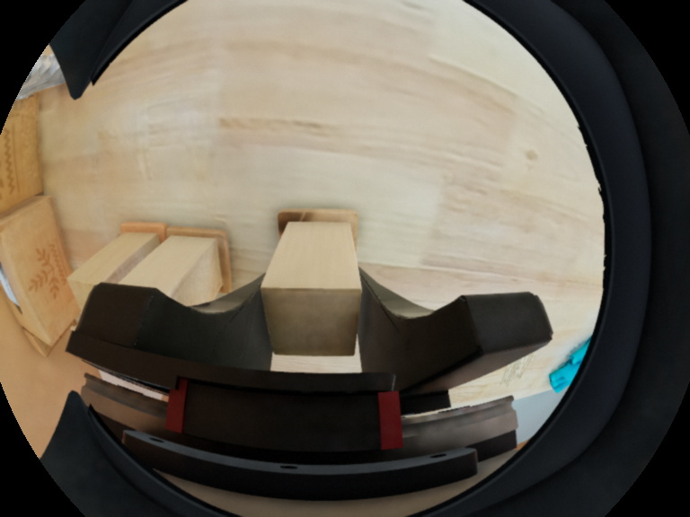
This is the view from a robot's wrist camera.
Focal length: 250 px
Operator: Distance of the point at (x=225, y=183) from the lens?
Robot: 15.9 cm
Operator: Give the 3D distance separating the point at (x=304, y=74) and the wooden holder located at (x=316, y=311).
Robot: 14.0 cm
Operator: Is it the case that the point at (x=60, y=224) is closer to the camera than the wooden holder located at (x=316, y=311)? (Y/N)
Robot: N
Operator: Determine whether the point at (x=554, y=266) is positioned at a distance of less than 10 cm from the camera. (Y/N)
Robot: N
